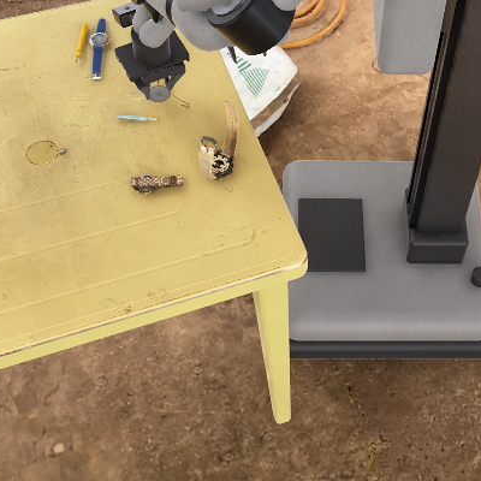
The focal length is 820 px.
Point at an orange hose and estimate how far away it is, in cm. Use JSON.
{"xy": [328, 24], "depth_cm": 249.4}
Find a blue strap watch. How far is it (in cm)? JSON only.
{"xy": [99, 46], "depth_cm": 146.0}
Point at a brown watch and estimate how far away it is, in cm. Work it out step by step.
Pixel: (138, 185)
Edge pixels: (131, 185), (182, 185)
Size in the image = 182 - 131 = 51 px
Physical size ≈ 7.9 cm
Depth = focal length × physical size / size in the image = 820 × 7.9 / 51 = 127.0 cm
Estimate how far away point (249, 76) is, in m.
2.294
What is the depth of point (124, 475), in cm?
173.4
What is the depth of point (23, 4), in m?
2.504
